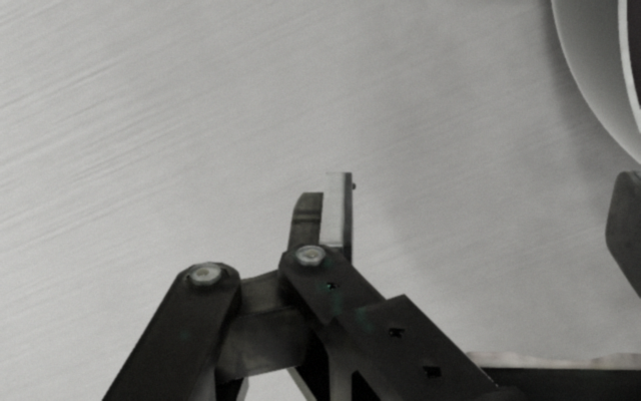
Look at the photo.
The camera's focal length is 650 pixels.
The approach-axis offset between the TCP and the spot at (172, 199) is 5 inches.
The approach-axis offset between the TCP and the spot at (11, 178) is 5 inches.
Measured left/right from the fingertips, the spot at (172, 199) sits 5 inches to the left.
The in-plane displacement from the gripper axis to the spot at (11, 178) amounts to 8 inches to the left and 3 inches down.
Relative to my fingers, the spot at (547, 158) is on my right.
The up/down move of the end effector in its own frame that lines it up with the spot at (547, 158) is 2 inches down.
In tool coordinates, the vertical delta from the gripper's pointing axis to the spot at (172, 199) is 3 inches down.
